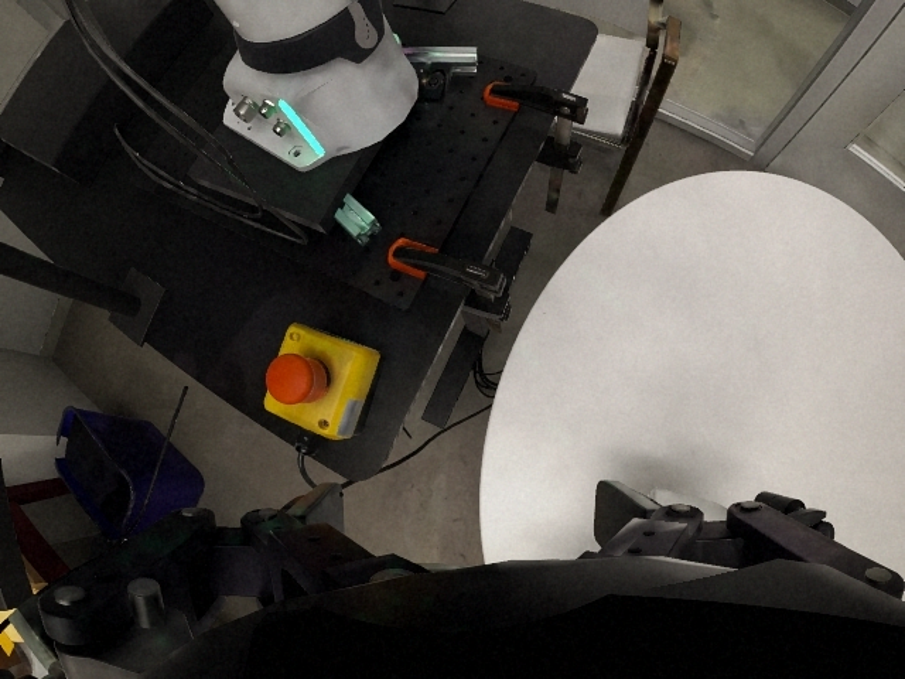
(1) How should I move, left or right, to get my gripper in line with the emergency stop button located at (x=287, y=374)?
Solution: Left.
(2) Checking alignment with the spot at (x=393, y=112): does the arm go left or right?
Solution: Left, that's it.
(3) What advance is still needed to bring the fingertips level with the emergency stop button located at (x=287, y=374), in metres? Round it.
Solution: About 0.14 metres.
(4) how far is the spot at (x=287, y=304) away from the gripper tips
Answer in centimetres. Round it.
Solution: About 33 centimetres.
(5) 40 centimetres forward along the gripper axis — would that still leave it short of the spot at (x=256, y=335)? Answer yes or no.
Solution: No
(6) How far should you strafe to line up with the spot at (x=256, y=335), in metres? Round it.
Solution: I'd say 0.20 metres left.
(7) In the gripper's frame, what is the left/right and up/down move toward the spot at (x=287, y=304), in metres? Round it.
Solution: In gripper coordinates, pointing the fingers straight at the spot at (x=287, y=304) calls for a shift of 0.17 metres left and 0.11 metres up.
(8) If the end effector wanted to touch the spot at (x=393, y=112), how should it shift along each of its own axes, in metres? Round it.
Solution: The gripper should go 0.06 metres left, 0.28 metres up and 0.20 metres forward.
